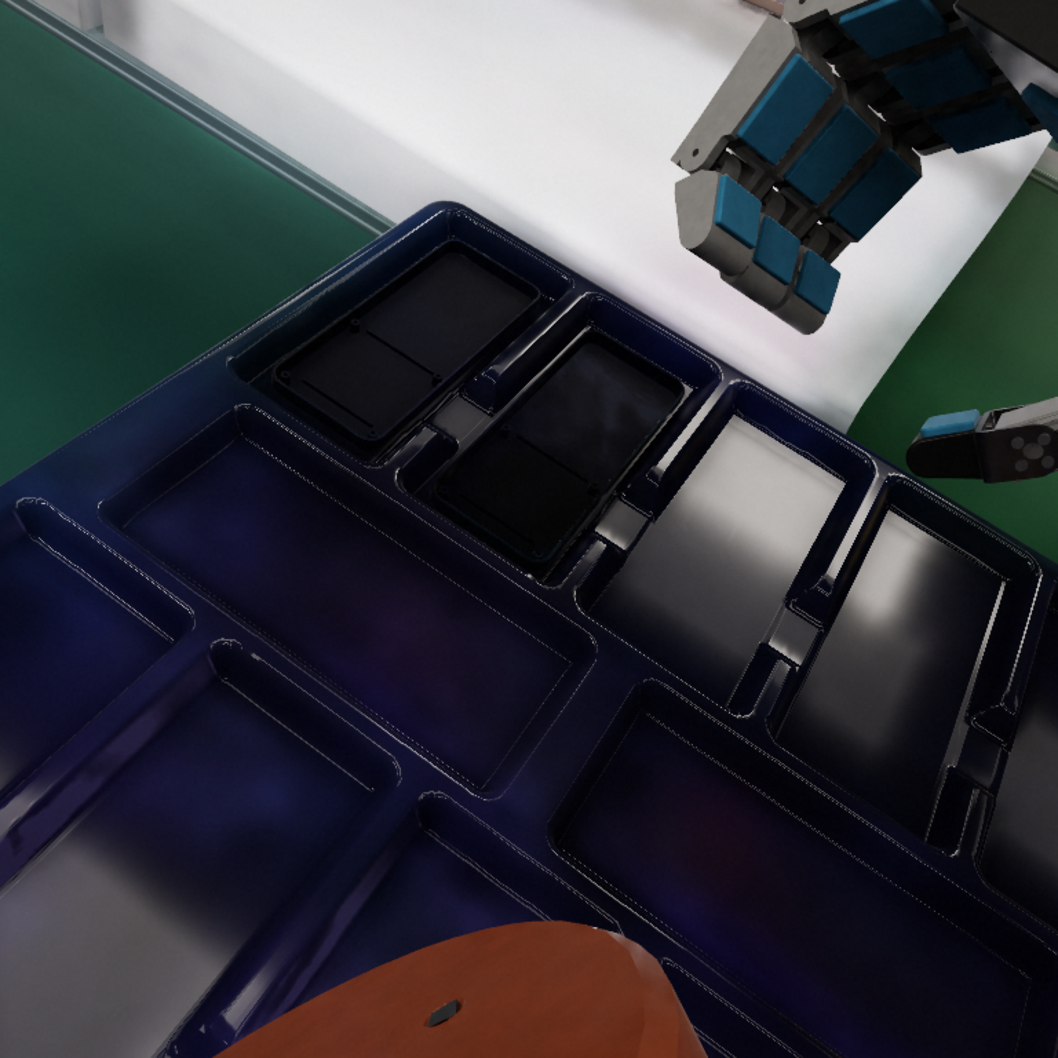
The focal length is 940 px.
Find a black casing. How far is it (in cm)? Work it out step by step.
Location: (605, 422)
Edges: (509, 406), (610, 487)
Apparent size = √((610 − 509)² + (487 − 406)²) = 129 px
Actual size ≈ 5.4 cm
Distance from the camera = focal length × actual size ÷ apparent size = 940 × 5.4 ÷ 129 = 39.3 cm
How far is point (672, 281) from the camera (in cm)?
42.3
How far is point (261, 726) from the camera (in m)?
0.285
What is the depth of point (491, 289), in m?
0.427
